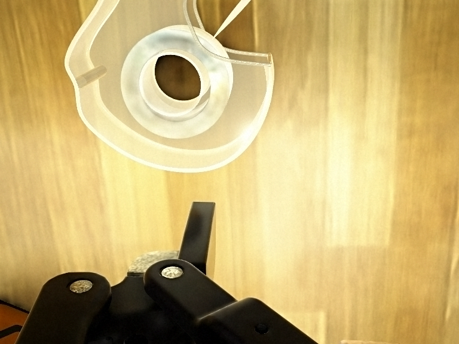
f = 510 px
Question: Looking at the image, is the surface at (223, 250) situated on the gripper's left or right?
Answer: left

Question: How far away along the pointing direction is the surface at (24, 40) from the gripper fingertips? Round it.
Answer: 2 in

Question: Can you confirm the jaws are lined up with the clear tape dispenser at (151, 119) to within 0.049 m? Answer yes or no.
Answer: no

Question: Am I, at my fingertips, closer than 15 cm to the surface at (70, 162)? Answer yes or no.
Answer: yes

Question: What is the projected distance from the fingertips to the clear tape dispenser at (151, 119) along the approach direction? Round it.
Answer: 1 in

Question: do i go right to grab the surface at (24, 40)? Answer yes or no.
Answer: no

